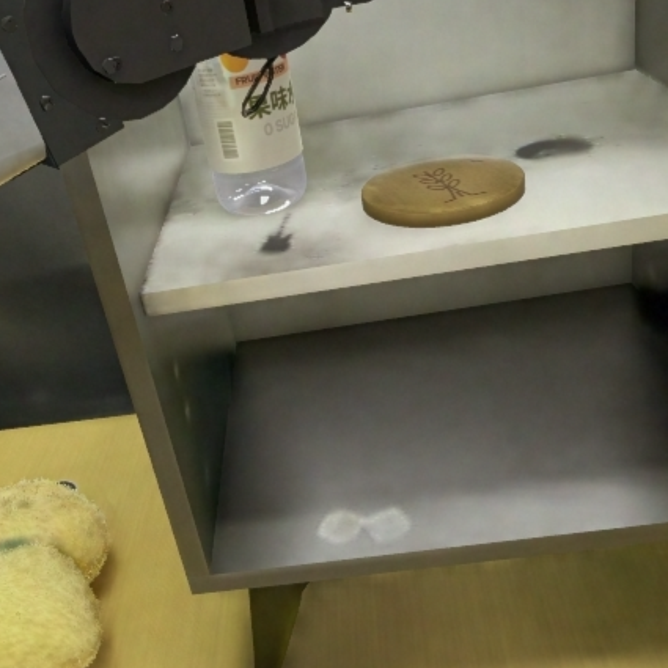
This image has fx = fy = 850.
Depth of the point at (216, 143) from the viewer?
Roughly 52.0 centimetres
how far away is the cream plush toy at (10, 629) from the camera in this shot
Roughly 60.6 centimetres
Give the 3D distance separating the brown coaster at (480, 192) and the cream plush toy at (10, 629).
Roughly 44.8 centimetres
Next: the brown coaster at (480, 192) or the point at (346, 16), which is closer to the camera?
The brown coaster at (480, 192)
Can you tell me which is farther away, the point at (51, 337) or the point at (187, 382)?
The point at (51, 337)
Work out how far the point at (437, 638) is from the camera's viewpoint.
Roughly 64.9 centimetres
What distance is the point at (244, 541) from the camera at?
Roughly 57.1 centimetres
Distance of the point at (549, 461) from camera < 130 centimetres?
Yes
